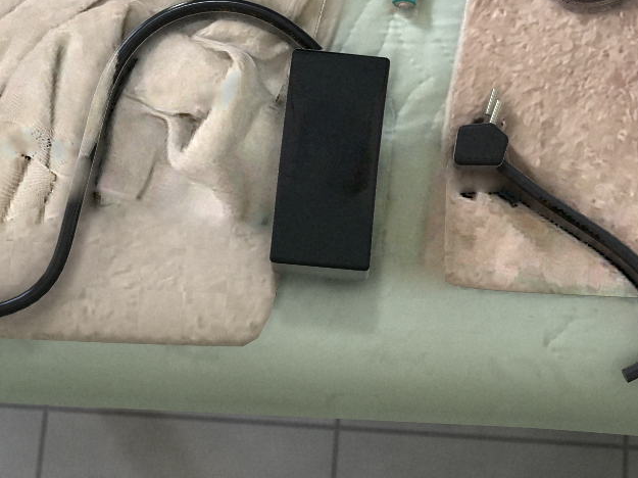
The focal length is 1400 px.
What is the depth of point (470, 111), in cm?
80.0
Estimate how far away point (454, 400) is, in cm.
79.4
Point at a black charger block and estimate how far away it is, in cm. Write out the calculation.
Position in the image: (310, 198)
Edge pixels: (318, 276), (340, 53)
Apparent span = sqrt((340 - 318)**2 + (276 - 53)**2) = 224 px
True span ~ 12.4 cm
Distance = focal length * true span / apparent span = 1400 * 12.4 / 224 = 77.5 cm
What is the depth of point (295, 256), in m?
0.74
